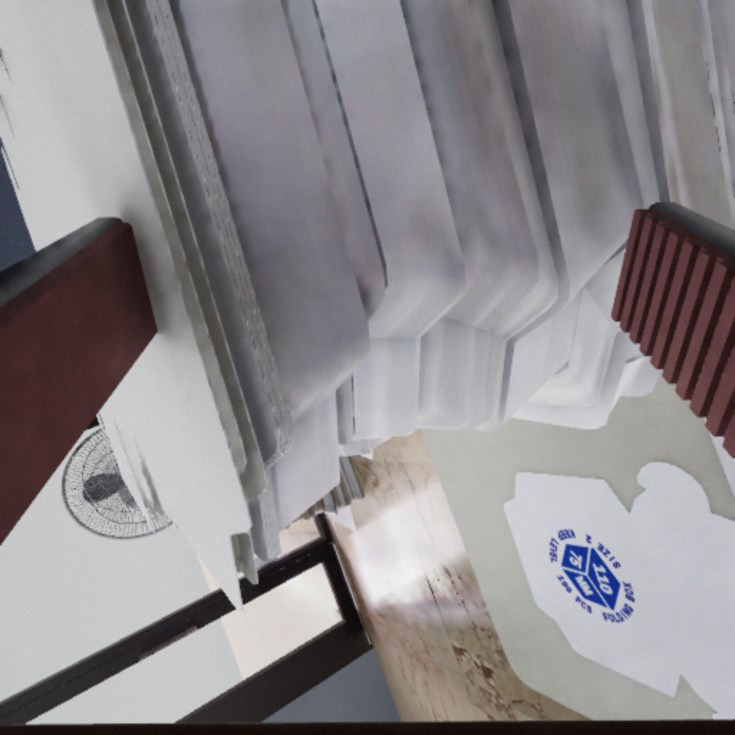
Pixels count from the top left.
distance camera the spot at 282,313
8.5cm

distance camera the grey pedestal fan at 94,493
175.3cm

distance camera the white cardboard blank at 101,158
9.1cm

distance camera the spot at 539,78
11.1cm

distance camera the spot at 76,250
7.7cm

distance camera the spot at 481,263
10.8cm

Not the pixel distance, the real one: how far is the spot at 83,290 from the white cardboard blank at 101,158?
3.2cm

